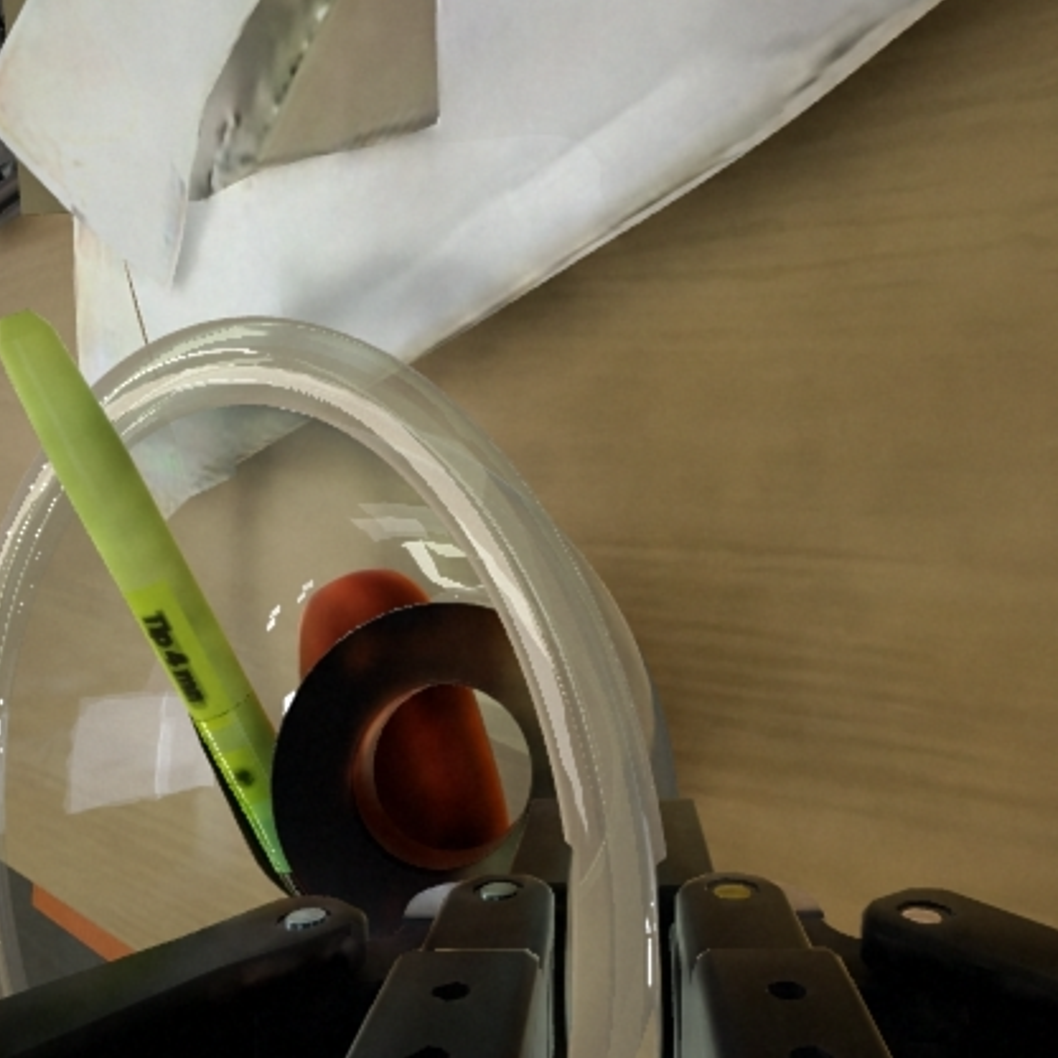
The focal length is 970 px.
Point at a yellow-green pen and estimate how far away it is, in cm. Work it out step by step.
Pixel: (69, 415)
Opposite edges: (12, 313), (225, 711)
Apparent size = √((225 − 12)² + (711 − 313)²) = 451 px
Actual size ≈ 8.3 cm
Distance from the camera = focal length × actual size ÷ apparent size = 970 × 8.3 ÷ 451 = 17.9 cm
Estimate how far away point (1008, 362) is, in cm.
18.1
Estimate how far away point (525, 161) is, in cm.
21.5
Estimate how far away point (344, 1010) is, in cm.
9.2
